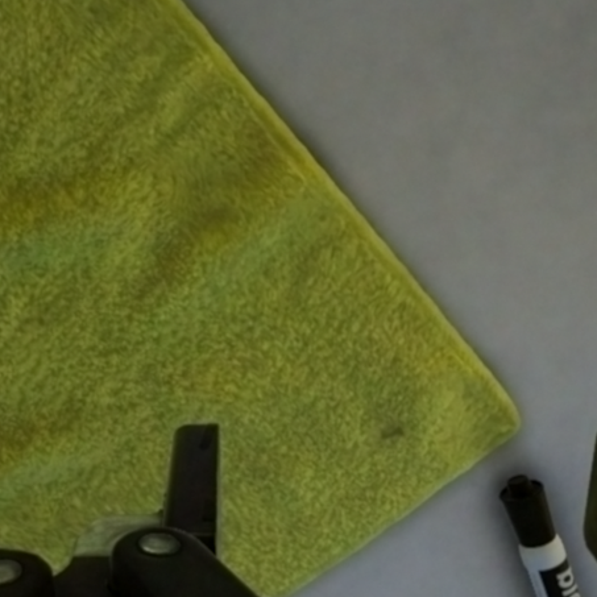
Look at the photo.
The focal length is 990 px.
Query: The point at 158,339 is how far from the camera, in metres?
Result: 0.384 metres
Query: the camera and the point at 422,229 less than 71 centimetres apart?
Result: yes
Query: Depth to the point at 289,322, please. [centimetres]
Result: 38.9 centimetres
